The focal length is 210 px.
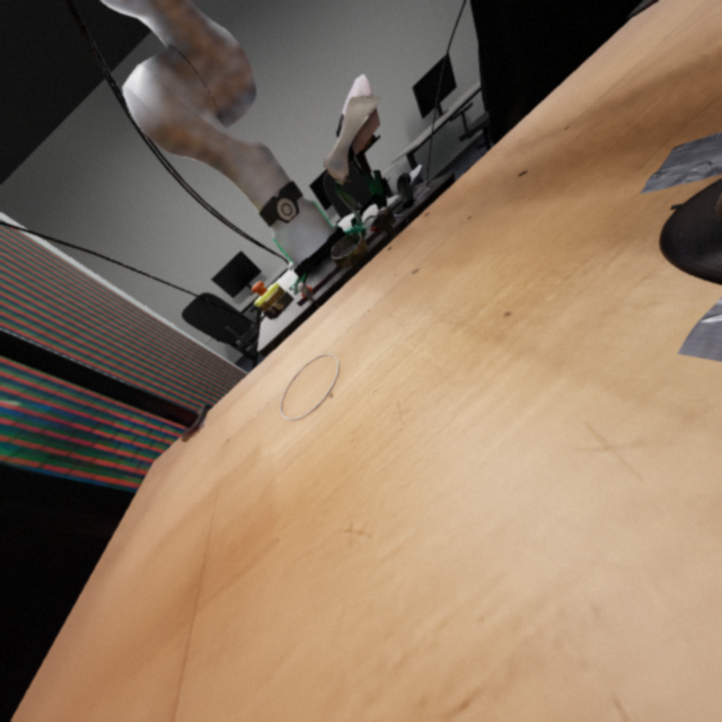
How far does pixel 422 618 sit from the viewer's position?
0.07 meters

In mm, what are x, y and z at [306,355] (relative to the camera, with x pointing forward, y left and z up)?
(273, 71, 7)

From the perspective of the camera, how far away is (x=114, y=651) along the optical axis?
0.492 feet

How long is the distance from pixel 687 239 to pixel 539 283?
0.05 m

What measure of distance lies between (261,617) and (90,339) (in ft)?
3.67

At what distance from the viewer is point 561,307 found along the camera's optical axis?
11.4 centimetres

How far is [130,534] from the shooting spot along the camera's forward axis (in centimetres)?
25.2

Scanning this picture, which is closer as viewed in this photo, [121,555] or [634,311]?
[634,311]

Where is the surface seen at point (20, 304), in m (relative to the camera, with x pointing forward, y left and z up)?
(0.642, 1.042, 0.175)

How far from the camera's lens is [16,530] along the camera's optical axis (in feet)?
1.04

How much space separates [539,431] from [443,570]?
66 millimetres

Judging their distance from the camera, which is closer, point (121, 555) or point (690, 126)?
point (690, 126)

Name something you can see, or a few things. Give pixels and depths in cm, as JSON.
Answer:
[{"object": "stop button", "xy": [280, 301], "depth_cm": 58.6}]

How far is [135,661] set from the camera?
5.27 inches

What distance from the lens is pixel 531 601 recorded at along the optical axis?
2.49 inches

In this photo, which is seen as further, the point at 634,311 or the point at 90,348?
the point at 90,348

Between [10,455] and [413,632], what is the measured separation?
811 mm

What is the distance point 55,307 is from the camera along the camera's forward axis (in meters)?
0.72
